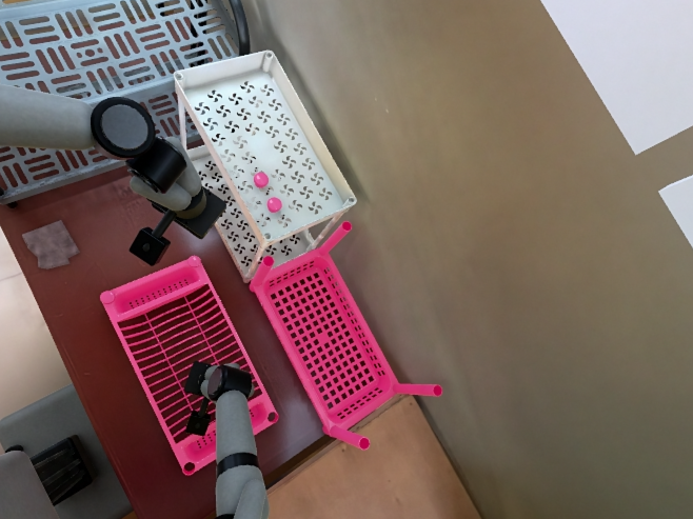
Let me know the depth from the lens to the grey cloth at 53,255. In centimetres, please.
90.1 cm, roughly.

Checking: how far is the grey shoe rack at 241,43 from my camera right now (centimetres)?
Roughly 83.4 cm from the viewpoint.

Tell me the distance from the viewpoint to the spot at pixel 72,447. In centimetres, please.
About 117.8 cm.

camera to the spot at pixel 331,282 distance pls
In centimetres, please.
Depth: 109.4 cm.

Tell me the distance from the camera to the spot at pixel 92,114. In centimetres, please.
I'd say 41.7 cm.

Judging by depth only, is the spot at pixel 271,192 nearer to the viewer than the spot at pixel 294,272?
yes

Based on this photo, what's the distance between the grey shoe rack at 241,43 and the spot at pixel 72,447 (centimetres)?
I'd say 124.2 cm.

